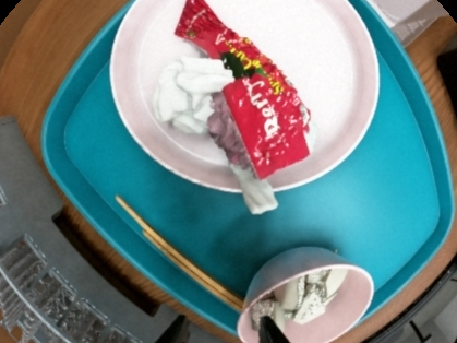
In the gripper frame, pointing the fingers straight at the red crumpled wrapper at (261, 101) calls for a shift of 0.7 inches right and 4.3 inches up.
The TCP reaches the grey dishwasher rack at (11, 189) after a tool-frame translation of 7.9 inches left, 2.6 inches up and 1.3 inches forward.
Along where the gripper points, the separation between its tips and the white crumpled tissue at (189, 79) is 1.2 inches.
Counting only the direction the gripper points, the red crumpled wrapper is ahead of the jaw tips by 1.1 inches.
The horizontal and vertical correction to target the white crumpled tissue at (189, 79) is 0.6 inches left and 4.7 inches up.
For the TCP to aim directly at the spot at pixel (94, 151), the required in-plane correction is 4.4 inches left and 3.4 inches up.
